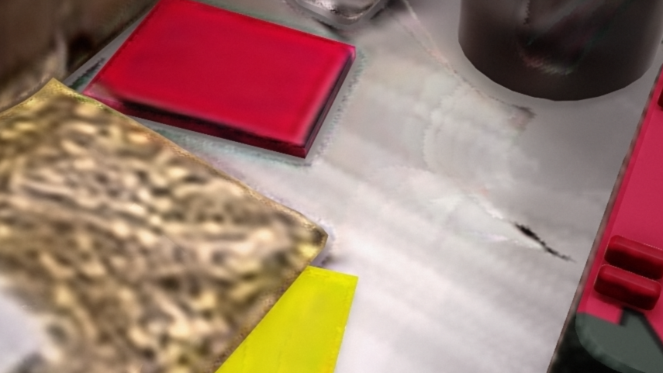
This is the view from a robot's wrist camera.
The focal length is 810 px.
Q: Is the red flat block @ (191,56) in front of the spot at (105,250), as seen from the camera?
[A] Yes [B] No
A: [B]
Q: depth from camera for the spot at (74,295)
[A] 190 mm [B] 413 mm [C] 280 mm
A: [C]
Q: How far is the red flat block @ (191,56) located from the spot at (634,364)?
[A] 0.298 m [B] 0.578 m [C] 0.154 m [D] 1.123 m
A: [A]
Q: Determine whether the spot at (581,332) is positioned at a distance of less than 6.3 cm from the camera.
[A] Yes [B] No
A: [B]
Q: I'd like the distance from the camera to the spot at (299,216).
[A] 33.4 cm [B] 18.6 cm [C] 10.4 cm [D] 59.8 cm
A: [A]
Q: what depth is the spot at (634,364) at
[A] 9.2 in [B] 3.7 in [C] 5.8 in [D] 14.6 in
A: [C]
